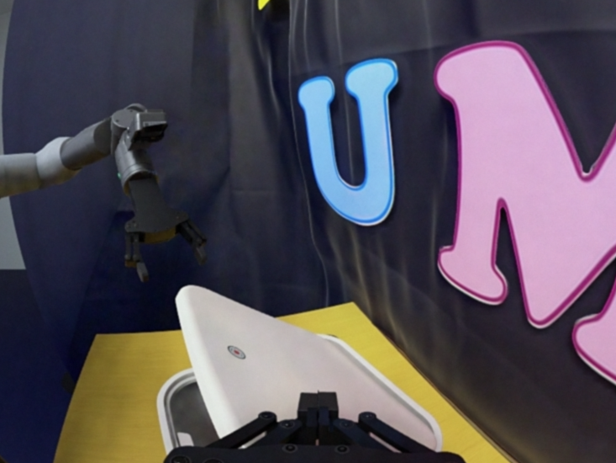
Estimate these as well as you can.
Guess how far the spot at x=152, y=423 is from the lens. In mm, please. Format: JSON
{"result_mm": 476}
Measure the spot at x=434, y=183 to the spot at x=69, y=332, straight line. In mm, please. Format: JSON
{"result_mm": 1636}
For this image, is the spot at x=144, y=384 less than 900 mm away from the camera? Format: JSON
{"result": true}
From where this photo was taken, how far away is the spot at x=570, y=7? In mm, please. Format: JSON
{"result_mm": 123}
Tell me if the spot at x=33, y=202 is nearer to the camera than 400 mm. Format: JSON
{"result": false}
